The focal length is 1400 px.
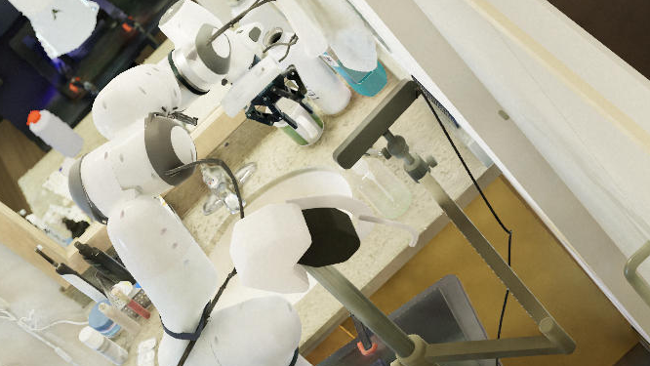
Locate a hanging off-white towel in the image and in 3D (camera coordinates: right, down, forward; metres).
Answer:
(327, 12), at (0.005, -0.308, 2.521)

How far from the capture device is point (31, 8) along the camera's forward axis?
2.745 meters

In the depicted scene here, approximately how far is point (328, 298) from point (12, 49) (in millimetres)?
792

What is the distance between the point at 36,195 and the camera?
117.04 inches

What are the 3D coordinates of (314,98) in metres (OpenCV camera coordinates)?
(-0.022, -0.182, 2.987)

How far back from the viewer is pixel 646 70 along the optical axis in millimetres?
3560

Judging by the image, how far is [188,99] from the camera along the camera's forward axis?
8.363 feet

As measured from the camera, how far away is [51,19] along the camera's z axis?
2.775 meters

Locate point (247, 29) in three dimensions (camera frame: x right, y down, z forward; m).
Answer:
(-0.147, -0.291, 2.656)

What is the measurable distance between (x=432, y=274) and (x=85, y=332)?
0.737m

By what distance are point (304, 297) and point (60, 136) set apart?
61.6 centimetres

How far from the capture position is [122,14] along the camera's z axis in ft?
9.301

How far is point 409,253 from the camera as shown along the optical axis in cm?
272.8

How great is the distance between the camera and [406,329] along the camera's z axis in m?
2.587

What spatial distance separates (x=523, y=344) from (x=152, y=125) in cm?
66.4
